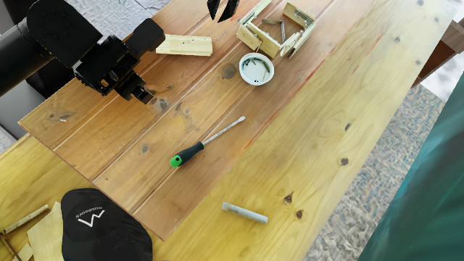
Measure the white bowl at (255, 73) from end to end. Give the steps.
True size ≈ 10.0 cm
Edges: (239, 69), (273, 69)
Size in the image = 273 - 239 = 34 px
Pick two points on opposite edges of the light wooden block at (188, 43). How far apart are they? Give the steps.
True size ≈ 11.8 cm
Edges: (169, 43), (211, 45)
Size in the image = √((211 - 169)² + (45 - 43)²) = 42 px
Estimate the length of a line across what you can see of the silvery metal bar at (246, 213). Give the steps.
True size ≈ 13.6 cm
Edges: (222, 205), (267, 221)
Size in the image = √((267 - 222)² + (221 - 205)²) = 48 px
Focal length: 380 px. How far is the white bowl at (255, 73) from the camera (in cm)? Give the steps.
Depth = focal length · true size / size in the image = 380 · 10.0 / 34 = 111.8 cm
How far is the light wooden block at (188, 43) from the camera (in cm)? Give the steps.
Depth = focal length · true size / size in the image = 380 · 11.8 / 42 = 106.8 cm
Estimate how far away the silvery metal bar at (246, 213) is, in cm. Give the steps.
Depth = focal length · true size / size in the image = 380 · 13.6 / 48 = 107.7 cm
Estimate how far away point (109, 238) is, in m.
0.914
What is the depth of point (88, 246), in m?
0.898
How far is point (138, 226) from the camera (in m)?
1.009
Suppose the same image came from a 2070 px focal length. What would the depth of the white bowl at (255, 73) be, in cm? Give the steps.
Depth = focal length · true size / size in the image = 2070 · 10.0 / 34 = 608.8 cm
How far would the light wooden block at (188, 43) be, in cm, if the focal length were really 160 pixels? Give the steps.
Depth = focal length · true size / size in the image = 160 · 11.8 / 42 = 45.0 cm
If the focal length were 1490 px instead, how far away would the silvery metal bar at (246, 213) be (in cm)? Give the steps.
Depth = focal length · true size / size in the image = 1490 · 13.6 / 48 = 422.2 cm
